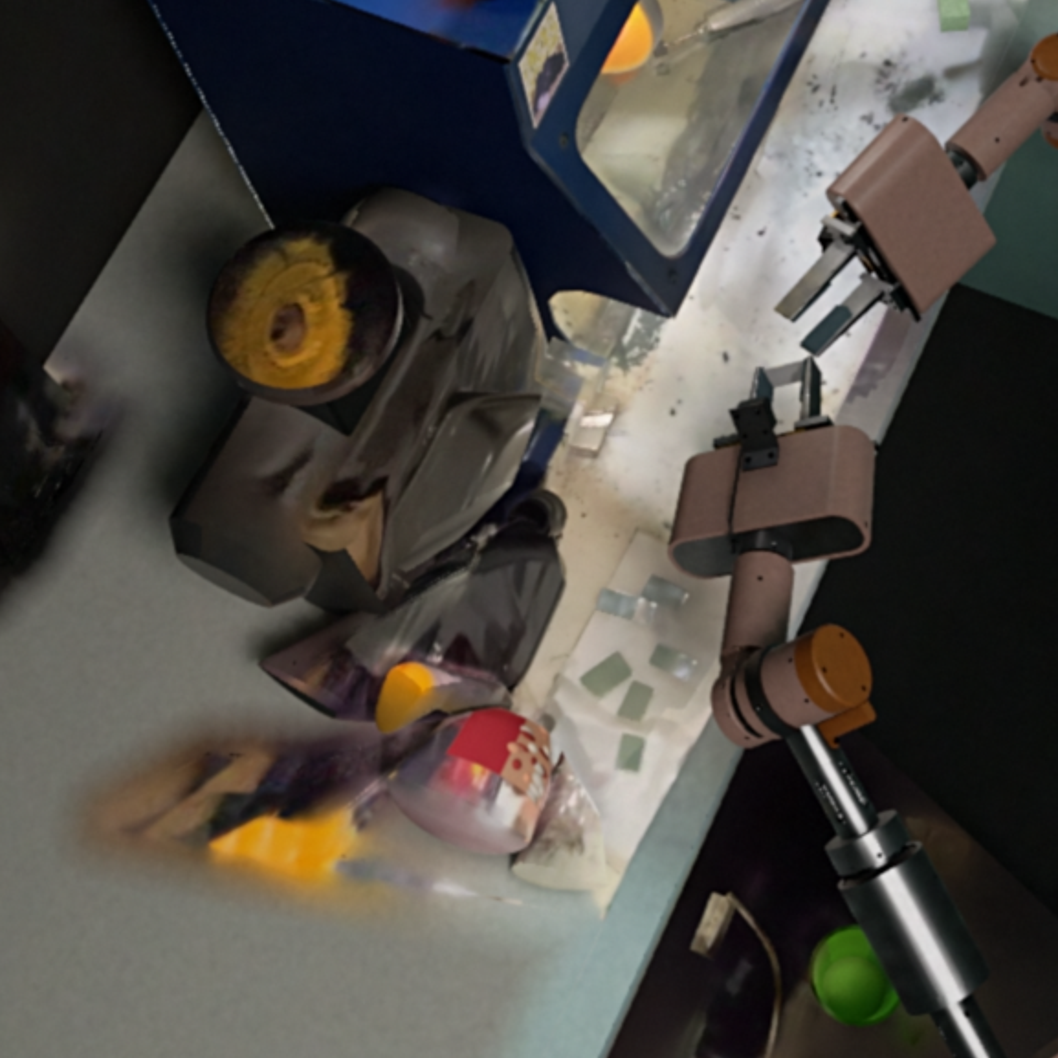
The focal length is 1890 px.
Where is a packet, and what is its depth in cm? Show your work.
Position in the image: (490, 802)
Edge pixels: (445, 843), (498, 707)
Span in pixels = √((498 - 445)² + (843 - 707)²) = 146 px
Actual span ≈ 10.9 cm
Depth = focal length · actual span / span in pixels = 1890 · 10.9 / 146 = 141.1 cm
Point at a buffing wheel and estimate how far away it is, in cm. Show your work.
Position in the image: (270, 307)
Edge pixels: (205, 312), (401, 312)
Span in pixels = 401 - 205 = 196 px
Actual span ≈ 13.8 cm
Depth = focal length · actual span / span in pixels = 1890 · 13.8 / 196 = 133.1 cm
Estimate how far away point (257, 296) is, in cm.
132.3
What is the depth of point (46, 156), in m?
1.568
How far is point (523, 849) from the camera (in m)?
1.425
